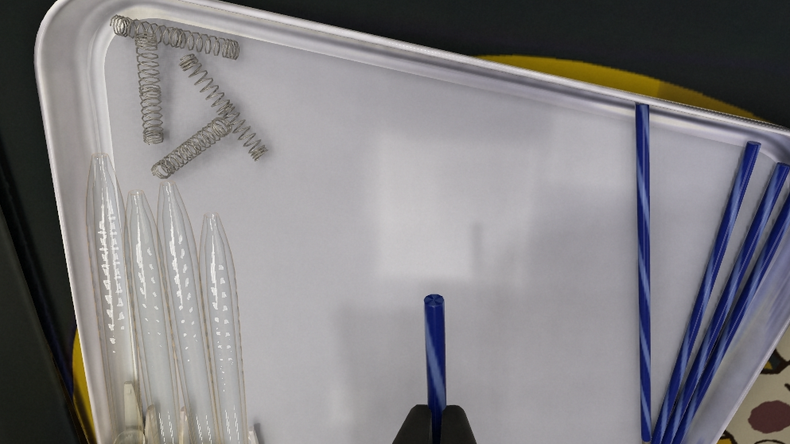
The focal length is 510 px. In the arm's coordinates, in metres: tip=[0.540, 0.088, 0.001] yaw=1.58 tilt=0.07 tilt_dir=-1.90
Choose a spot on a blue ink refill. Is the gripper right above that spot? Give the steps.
Blue ink refill: at (718, 348)
Going straight down, the gripper lands at: (459, 264)
Offset right in the picture ≈ 0.073 m
Offset up in the picture ≈ -0.023 m
Picture right, in the arm's axes = (cos(yaw), sin(yaw)) = (cos(1.58), sin(1.58)) = (-0.009, 1.000)
Picture up, in the arm's axes = (-sin(yaw), cos(yaw)) = (-1.000, -0.009)
Move = offset right · picture right + offset up · picture up = 0.073 · (-0.009, 1.000) + (-0.023) · (-1.000, -0.009) = (0.022, 0.073) m
Target = tip + move = (0.540, 0.088) + (0.022, 0.073) = (0.562, 0.161) m
Length of the move = √(0.022² + 0.073²) = 0.076 m
Lined up (within 0.02 m)? 0.076 ≥ 0.02, so no
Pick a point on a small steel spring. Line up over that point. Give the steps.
Small steel spring: at (187, 63)
Going straight down, the gripper lands at: (459, 264)
Offset right in the picture ≈ -0.062 m
Offset up in the picture ≈ 0.054 m
Picture right, in the arm's axes = (cos(yaw), sin(yaw)) = (cos(1.58), sin(1.58)) = (-0.009, 1.000)
Picture up, in the arm's axes = (-sin(yaw), cos(yaw)) = (-1.000, -0.009)
Move = offset right · picture right + offset up · picture up = -0.062 · (-0.009, 1.000) + 0.054 · (-1.000, -0.009) = (-0.053, -0.062) m
Target = tip + move = (0.540, 0.088) + (-0.053, -0.062) = (0.487, 0.026) m
Length of the move = √((-0.053)² + (-0.062)²) = 0.082 m
Already lined up (within 0.02 m)? 0.082 ≥ 0.02, so no
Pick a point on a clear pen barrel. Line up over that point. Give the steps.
Clear pen barrel: at (221, 339)
Going straight down, the gripper lands at: (459, 264)
Offset right in the picture ≈ -0.066 m
Offset up in the picture ≈ -0.021 m
Picture right, in the arm's axes = (cos(yaw), sin(yaw)) = (cos(1.58), sin(1.58)) = (-0.009, 1.000)
Picture up, in the arm's axes = (-sin(yaw), cos(yaw)) = (-1.000, -0.009)
Move = offset right · picture right + offset up · picture up = -0.066 · (-0.009, 1.000) + (-0.021) · (-1.000, -0.009) = (0.022, -0.066) m
Target = tip + move = (0.540, 0.088) + (0.022, -0.066) = (0.562, 0.022) m
Length of the move = √(0.022² + (-0.066)²) = 0.070 m
Already lined up (within 0.02 m)? 0.070 ≥ 0.02, so no
